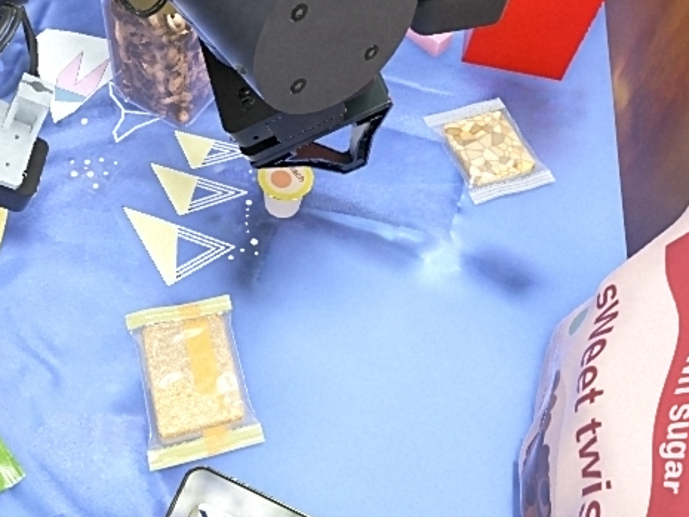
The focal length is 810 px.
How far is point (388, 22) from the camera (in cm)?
23.6
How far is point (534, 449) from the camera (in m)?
0.455
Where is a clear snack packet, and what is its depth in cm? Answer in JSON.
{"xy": [498, 160], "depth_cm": 62.4}
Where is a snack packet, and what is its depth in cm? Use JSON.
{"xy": [185, 422], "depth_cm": 48.8}
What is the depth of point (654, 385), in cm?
37.6
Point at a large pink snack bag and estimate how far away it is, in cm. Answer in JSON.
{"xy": [655, 479], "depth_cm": 34.8}
